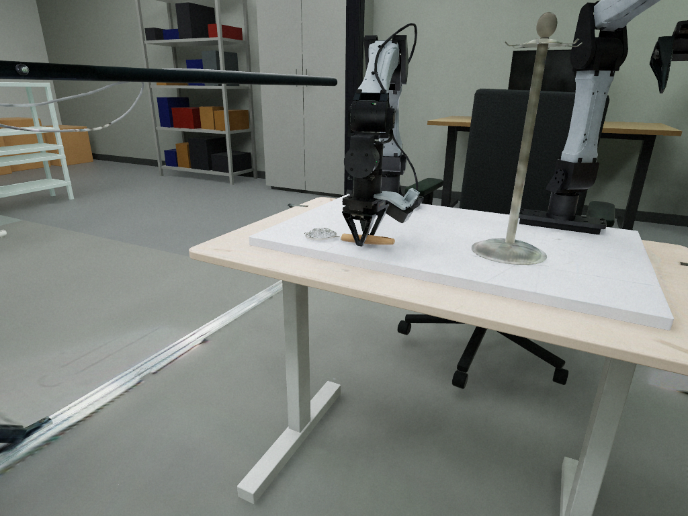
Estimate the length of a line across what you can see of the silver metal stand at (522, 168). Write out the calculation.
Real span: about 44.6 cm
Opposite edges: (507, 263), (548, 12)
Span in the image = sqrt((548 - 507)^2 + (263 - 12)^2) = 254 px
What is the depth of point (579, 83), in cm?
97.4
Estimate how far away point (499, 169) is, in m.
1.70
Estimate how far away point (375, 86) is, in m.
0.85
